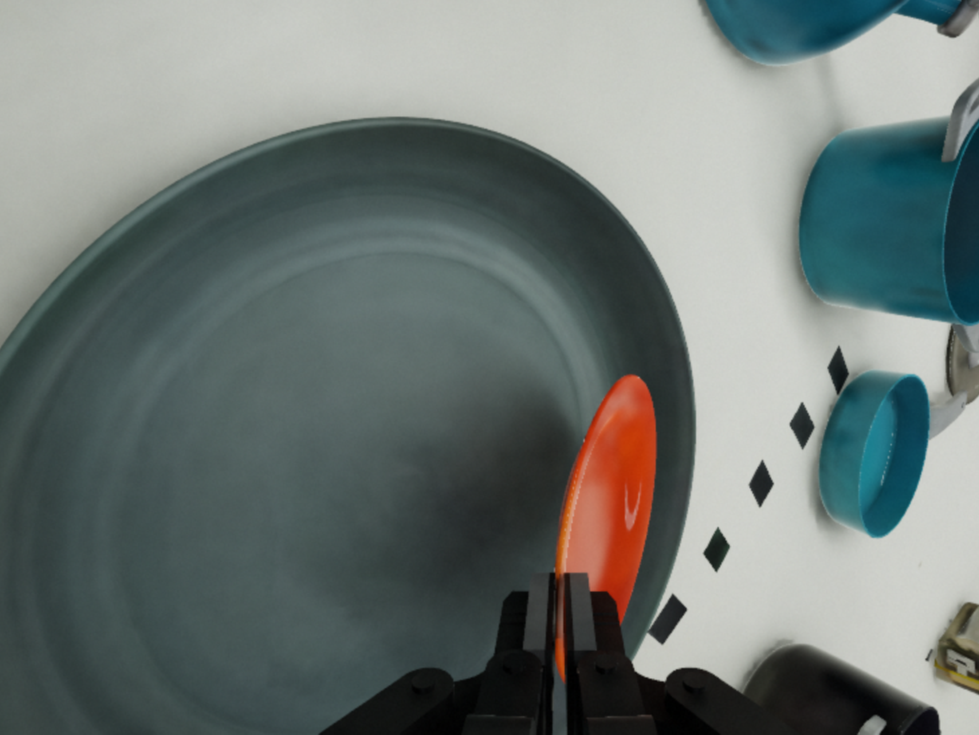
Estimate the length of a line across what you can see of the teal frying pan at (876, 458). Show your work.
True size ≈ 11.6 cm
Edges: (835, 520), (917, 375)
Size in the image = √((917 - 835)² + (520 - 375)²) = 167 px
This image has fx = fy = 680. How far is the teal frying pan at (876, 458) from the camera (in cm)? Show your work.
Distance = focal length · true size / size in the image = 680 · 11.6 / 167 = 47.2 cm
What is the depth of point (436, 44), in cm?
23.1
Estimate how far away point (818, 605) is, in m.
0.48
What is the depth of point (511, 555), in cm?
28.0
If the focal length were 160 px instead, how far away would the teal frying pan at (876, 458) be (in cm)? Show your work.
Distance = focal length · true size / size in the image = 160 · 11.6 / 167 = 11.1 cm
